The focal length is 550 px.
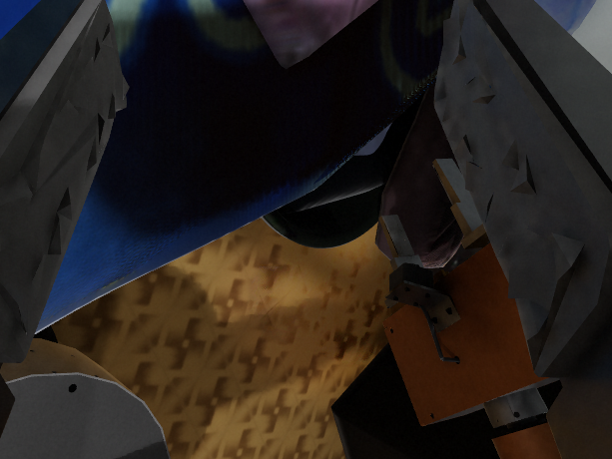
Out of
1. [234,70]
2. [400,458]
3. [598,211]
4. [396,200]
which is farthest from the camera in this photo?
[400,458]

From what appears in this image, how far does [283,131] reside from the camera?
208 millimetres

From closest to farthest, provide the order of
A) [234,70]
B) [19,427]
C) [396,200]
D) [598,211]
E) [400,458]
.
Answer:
[598,211] < [234,70] < [396,200] < [19,427] < [400,458]

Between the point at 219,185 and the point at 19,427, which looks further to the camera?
the point at 19,427

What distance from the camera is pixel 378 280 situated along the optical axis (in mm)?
1932

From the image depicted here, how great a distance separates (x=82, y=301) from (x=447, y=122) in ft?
0.525

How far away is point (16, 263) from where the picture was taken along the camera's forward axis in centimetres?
4.1

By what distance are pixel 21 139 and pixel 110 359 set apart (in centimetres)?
126.8

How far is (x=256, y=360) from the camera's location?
155.5 centimetres

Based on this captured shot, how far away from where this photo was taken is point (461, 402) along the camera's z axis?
1.334ft

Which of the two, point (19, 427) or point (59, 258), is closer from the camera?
point (59, 258)

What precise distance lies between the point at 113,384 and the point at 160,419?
0.567 meters

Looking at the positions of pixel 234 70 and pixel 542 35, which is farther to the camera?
pixel 234 70

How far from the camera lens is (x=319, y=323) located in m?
1.736

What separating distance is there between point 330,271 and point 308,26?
155.7 centimetres

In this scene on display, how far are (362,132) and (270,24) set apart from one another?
7.8 centimetres

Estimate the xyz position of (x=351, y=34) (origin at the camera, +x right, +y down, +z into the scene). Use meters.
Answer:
(0.019, -0.081, 0.226)

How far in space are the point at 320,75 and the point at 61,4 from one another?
6.61 inches

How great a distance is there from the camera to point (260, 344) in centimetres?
155.5

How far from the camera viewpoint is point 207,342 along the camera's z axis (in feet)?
4.619

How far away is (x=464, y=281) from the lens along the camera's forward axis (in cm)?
39.1

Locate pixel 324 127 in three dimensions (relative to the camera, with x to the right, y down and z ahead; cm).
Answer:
(0.7, -4.2, 22.5)

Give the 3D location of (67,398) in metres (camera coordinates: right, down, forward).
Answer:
(-0.336, 0.237, 0.775)
